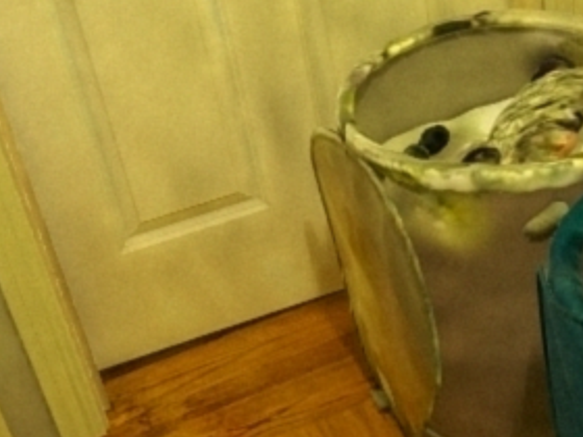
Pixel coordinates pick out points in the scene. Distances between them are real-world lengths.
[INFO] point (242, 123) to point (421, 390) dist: 0.50 metres.
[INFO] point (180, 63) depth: 1.50 metres.
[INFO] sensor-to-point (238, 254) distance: 1.70 metres.
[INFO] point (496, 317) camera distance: 1.30 metres.
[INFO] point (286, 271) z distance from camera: 1.75 metres.
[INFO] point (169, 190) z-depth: 1.60 metres.
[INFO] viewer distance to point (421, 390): 1.35 metres.
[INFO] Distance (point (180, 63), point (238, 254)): 0.36 metres.
